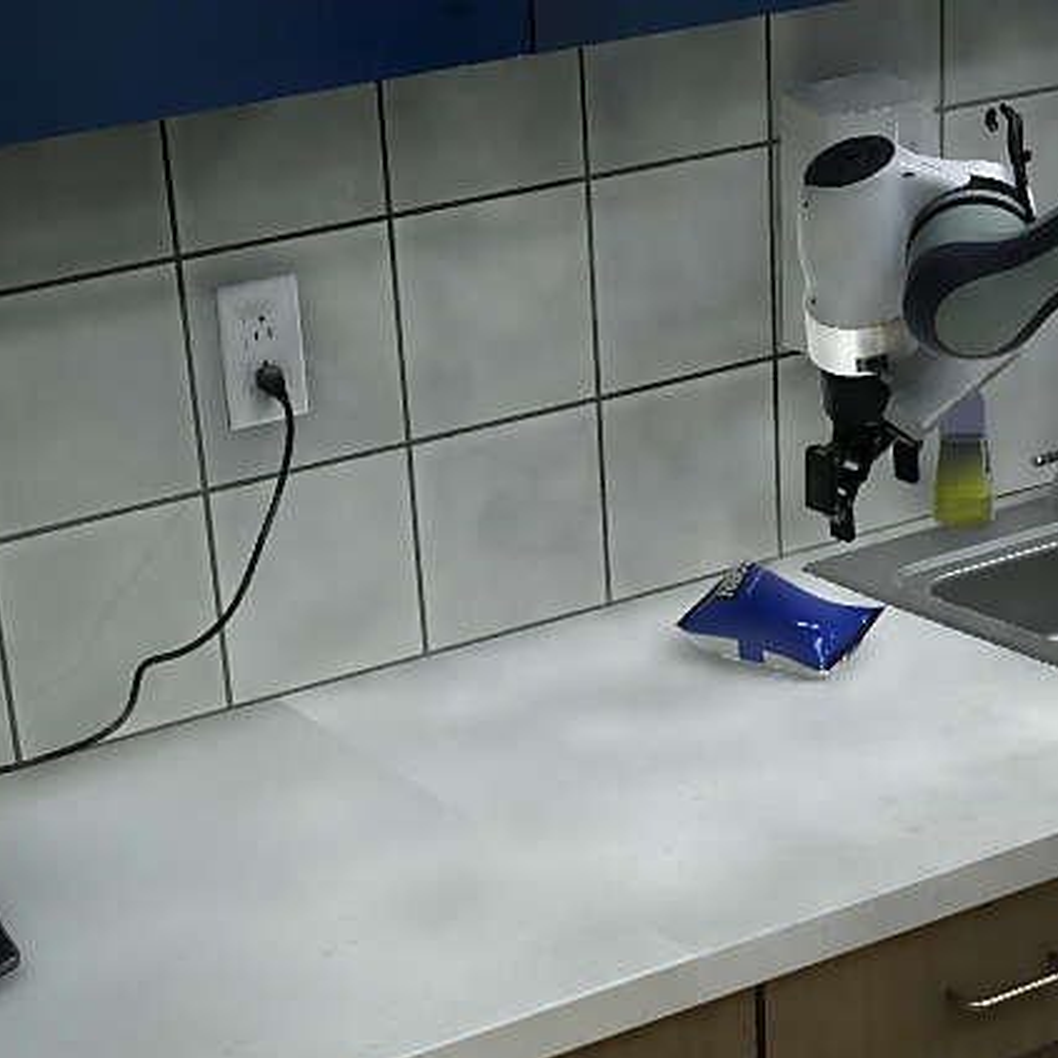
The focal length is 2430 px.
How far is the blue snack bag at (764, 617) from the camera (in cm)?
208.3
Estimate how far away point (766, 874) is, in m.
1.754
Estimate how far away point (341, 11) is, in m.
1.613
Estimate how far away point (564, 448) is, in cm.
224.1
